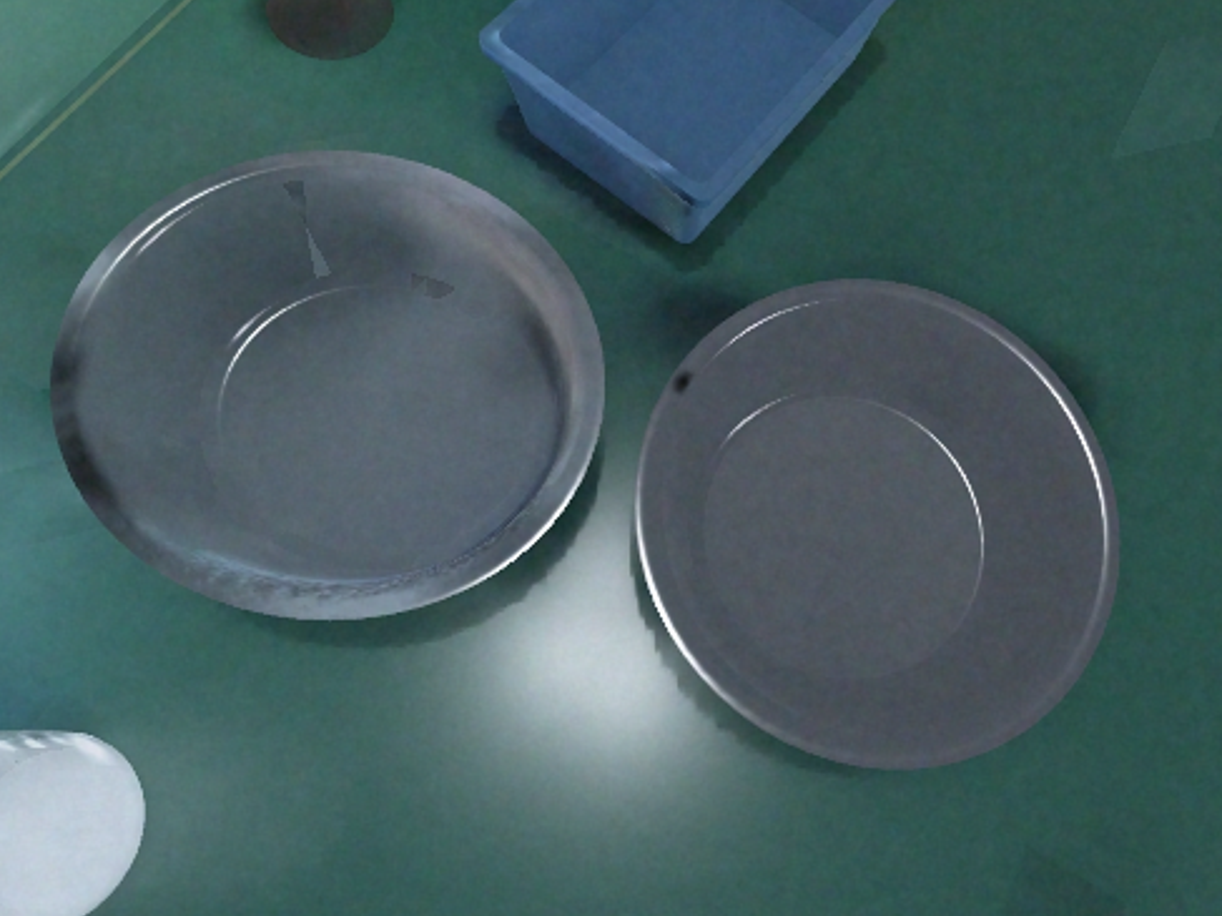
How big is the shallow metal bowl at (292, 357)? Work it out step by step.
Real size ≈ 16.1 cm
Edge pixels: (50, 385), (604, 385)
Size in pixels = 604 − 50 = 554 px
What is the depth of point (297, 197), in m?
0.29
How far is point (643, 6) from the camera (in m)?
0.38
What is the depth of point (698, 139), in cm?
36.5
